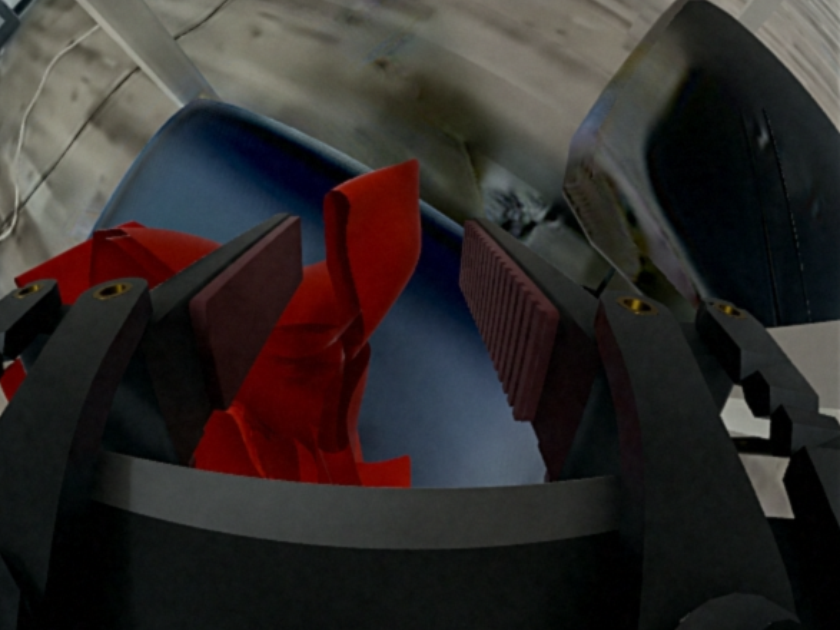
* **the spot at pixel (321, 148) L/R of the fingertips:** Left
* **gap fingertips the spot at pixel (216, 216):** 0.176 m
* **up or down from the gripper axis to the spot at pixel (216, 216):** Down
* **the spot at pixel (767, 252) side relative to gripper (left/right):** Right
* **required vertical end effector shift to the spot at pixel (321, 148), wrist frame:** 0.031 m up
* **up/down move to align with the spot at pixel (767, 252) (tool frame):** 0.014 m down
